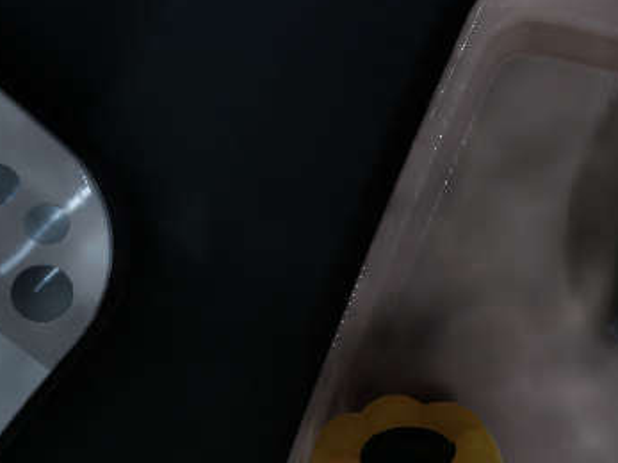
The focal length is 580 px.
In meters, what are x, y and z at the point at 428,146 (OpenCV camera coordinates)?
(0.031, -0.021, 0.145)

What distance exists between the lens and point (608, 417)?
0.526 ft

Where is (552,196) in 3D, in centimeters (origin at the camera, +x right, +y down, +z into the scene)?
(6.8, -0.9, 15.3)

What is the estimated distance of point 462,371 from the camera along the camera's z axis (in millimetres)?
165

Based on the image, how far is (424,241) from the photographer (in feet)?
0.53

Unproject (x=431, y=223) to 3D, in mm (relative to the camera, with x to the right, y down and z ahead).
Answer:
(35, -2, 159)

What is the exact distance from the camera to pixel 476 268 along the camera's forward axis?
15.9cm

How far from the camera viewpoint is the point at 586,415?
0.529ft

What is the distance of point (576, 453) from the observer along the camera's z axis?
0.536ft

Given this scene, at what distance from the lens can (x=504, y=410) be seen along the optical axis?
0.17 meters

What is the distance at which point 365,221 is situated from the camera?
0.541 feet

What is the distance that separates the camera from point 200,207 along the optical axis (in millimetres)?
172
